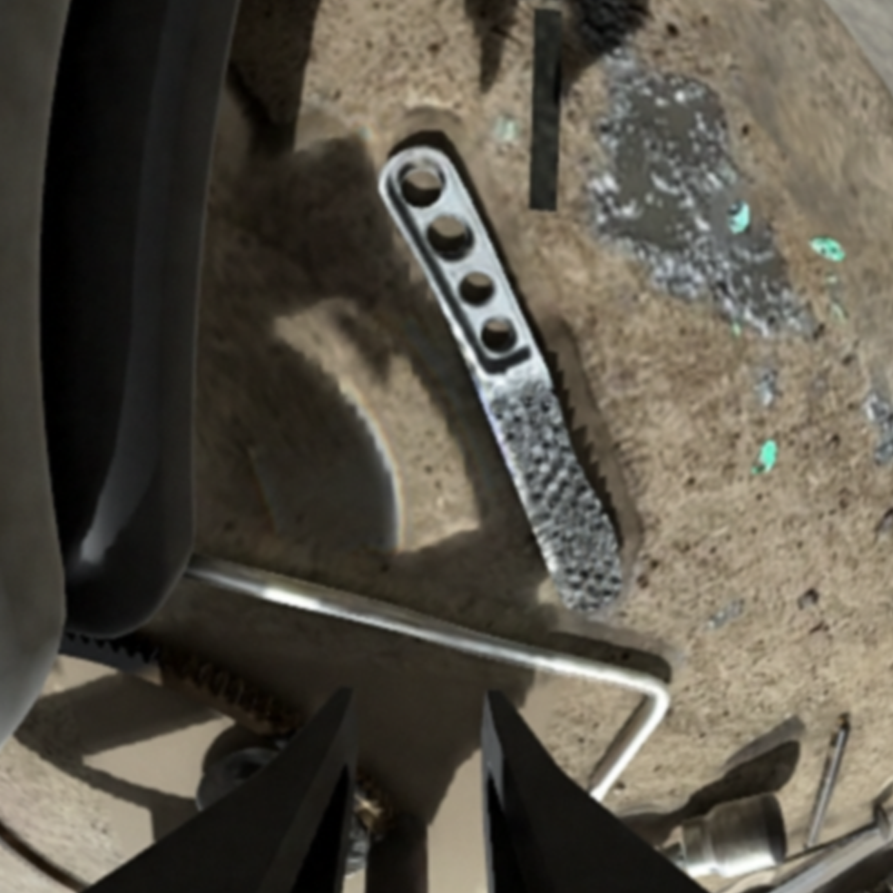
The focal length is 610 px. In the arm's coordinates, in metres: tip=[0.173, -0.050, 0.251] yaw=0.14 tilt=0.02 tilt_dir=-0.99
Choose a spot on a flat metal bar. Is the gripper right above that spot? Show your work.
Flat metal bar: pixel (533, 422)
Spot straight below the gripper: (430, 437)
Error right in the image ≈ 0.042 m
Error up in the image ≈ 0.010 m
Image right, in the arm's axes = (cos(yaw), sin(yaw)) = (cos(0.14), sin(0.14)) = (0.990, 0.140)
Image up, in the arm's axes = (-sin(yaw), cos(yaw)) = (-0.140, 0.990)
Move = error right × image right + error up × image up = 0.042 × (0.990, 0.140) + 0.010 × (-0.140, 0.990) = (0.040, 0.016) m
New position = tip + move = (0.173, -0.050) + (0.040, 0.016) = (0.213, -0.034) m
Distance to move = √(0.040² + 0.016²) = 0.043 m
Lined up (within 0.02 m)? 0.043 ≥ 0.02, so no
